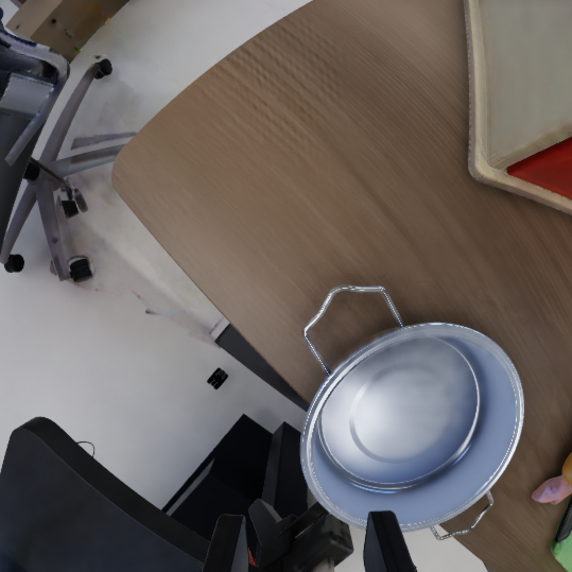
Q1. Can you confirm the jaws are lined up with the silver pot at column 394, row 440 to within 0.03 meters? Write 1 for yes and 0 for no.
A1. 0

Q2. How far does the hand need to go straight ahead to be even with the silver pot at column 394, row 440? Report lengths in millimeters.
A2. About 70 millimeters

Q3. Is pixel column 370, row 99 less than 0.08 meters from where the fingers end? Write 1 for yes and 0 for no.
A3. 0

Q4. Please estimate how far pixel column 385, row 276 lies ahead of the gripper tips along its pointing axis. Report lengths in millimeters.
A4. About 71 millimeters

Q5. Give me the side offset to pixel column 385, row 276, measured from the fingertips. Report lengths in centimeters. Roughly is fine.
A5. 4 centimeters right

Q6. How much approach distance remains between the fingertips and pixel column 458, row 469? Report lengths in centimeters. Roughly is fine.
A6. About 6 centimeters

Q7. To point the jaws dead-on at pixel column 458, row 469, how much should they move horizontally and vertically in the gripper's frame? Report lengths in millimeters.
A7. 79 millimeters right; 23 millimeters down

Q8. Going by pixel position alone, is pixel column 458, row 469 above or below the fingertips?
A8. Above

